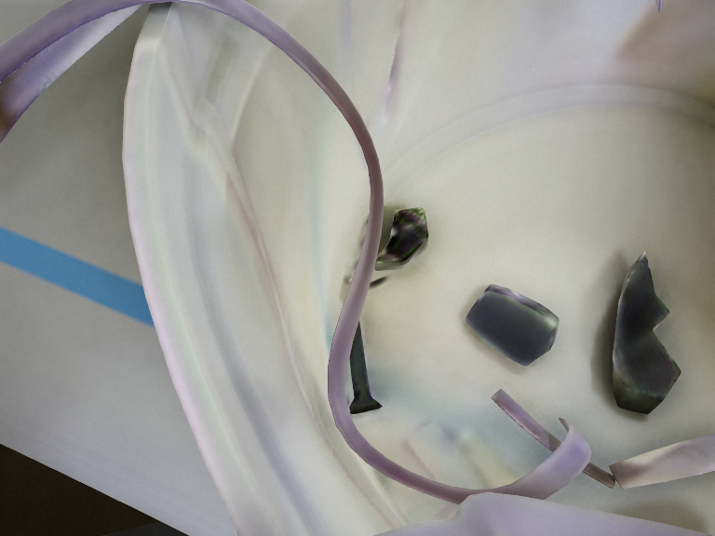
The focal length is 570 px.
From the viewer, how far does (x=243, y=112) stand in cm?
8.4

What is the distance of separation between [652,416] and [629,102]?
0.258 ft

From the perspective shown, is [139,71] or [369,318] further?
[369,318]

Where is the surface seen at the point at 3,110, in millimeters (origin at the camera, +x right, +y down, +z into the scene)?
(-61, -27, 98)

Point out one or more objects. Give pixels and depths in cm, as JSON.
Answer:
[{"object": "small dark angular chunk", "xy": [396, 252], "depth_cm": 13.1}, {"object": "dark flared strip", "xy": [364, 400], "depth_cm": 12.7}, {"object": "purple ribbon", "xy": [56, 36], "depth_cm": 6.0}, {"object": "small dark block", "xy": [500, 327], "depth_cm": 12.9}, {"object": "dark jagged fragment", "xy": [648, 366], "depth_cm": 11.9}]

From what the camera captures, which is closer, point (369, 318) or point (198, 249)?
point (198, 249)

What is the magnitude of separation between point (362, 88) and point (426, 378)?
0.213 feet

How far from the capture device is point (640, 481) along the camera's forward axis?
0.101m

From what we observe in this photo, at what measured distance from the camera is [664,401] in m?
0.123

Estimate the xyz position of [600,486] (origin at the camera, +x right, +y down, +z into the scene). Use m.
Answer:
(0.051, 0.046, 0.119)

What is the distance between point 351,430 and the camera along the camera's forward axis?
8.4cm

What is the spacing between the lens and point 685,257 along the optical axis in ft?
0.439

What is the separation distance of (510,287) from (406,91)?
0.168 feet

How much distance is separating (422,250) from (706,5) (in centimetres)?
8.1

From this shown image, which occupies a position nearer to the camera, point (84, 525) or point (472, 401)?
point (472, 401)

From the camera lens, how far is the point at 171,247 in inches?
2.15

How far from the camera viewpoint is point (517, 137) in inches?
5.77

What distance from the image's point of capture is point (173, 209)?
61 mm
